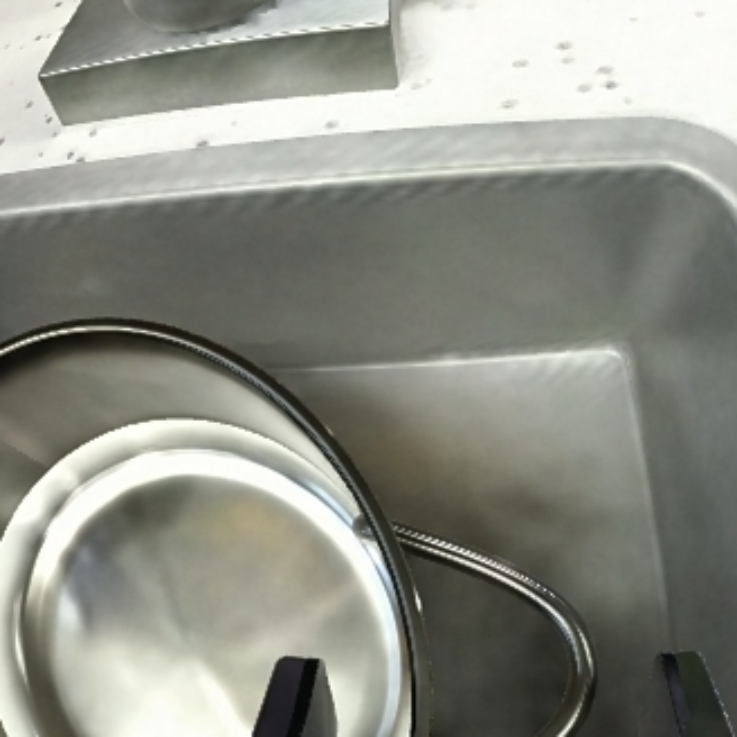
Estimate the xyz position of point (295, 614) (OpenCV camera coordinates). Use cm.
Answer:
(-2.0, 6.2, 15.2)

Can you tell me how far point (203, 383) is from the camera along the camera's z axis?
0.133m

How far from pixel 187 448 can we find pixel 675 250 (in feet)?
0.442

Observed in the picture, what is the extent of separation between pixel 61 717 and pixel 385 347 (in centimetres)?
14.3

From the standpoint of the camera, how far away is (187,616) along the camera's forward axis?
0.511ft

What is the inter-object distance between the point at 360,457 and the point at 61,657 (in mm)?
106

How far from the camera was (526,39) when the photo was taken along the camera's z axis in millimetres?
133

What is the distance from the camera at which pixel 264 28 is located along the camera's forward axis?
121mm

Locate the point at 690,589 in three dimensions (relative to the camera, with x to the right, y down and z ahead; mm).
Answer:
(71, 54, 127)

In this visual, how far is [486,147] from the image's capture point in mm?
117

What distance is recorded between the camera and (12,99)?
0.156 metres

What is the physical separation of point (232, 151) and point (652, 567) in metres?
0.139

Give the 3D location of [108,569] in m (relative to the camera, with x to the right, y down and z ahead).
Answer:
(-0.073, 0.058, 0.164)

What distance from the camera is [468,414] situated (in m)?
0.168

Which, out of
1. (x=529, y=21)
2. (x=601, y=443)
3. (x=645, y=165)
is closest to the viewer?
(x=645, y=165)

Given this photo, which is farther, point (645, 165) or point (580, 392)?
point (580, 392)

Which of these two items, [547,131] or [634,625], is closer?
[547,131]

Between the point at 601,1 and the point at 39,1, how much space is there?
19.2 cm

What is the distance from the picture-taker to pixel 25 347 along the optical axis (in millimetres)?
123

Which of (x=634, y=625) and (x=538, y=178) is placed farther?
(x=634, y=625)

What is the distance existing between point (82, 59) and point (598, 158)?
0.122 metres

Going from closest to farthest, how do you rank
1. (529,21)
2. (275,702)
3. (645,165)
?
(275,702) < (645,165) < (529,21)

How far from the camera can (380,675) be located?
14.3 cm
